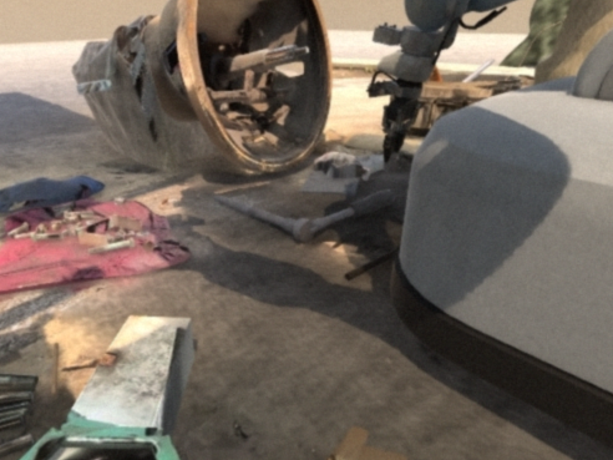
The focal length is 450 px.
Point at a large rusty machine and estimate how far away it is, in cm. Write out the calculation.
Pixel: (178, 110)
Opposite edges: (164, 8), (297, 164)
Span in the image = √((297 - 164)² + (164 - 8)²) = 205 px
True span ≈ 44.7 cm
Depth = focal length · true span / span in the image = 450 · 44.7 / 205 = 98.1 cm
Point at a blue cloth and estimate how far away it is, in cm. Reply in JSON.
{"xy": [51, 191], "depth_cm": 91.9}
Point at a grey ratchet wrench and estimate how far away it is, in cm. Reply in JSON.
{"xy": [376, 200], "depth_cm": 88.8}
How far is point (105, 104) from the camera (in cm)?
115.6
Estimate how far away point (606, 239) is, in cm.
30.1
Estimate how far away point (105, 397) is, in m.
0.362
